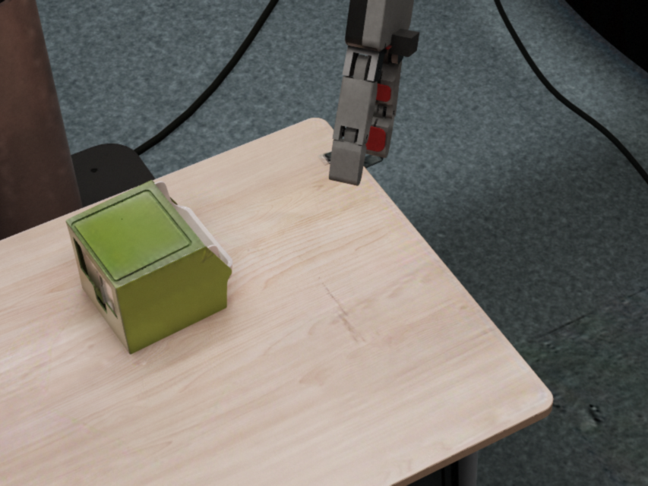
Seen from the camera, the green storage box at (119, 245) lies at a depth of 1.82 meters.
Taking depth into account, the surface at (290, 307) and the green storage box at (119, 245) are 0.24 meters apart.
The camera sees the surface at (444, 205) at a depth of 2.88 meters.
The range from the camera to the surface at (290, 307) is 1.91 meters.
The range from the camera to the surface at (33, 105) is 2.12 meters.
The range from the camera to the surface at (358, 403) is 1.80 meters.
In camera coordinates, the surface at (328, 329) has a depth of 1.88 meters.
